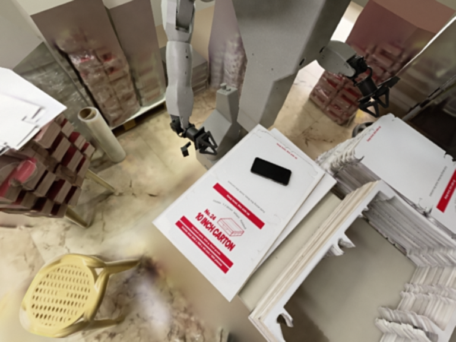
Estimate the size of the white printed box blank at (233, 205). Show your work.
True span ≈ 61.4 cm
Endpoints: (194, 258), (280, 143)
Apparent span = √((280 - 194)² + (258 - 143)²) = 144 px
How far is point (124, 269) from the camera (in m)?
1.148
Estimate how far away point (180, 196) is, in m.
0.801
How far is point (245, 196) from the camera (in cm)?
82.9
